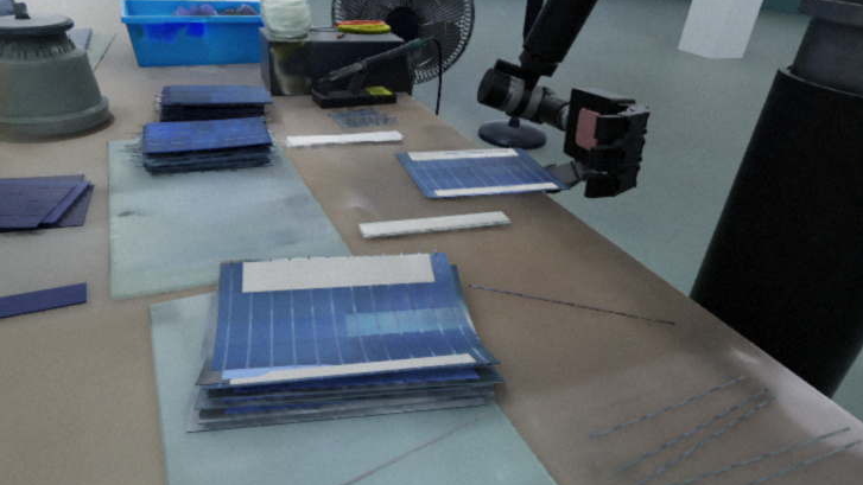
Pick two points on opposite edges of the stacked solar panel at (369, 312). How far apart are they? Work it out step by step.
Real span ≈ 20.9 cm
Edges: (217, 326), (460, 304)
Span in pixels = √((460 − 217)² + (326 − 304)²) = 244 px
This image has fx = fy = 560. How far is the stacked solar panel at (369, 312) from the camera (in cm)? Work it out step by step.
Distance = focal length × real span ÷ span in pixels = 560 × 20.9 ÷ 244 = 48.0 cm
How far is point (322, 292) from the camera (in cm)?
50.0
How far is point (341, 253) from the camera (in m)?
0.59
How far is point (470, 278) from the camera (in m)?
0.57
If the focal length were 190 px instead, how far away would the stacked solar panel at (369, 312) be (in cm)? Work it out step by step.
Distance = focal length × real span ÷ span in pixels = 190 × 20.9 ÷ 244 = 16.3 cm
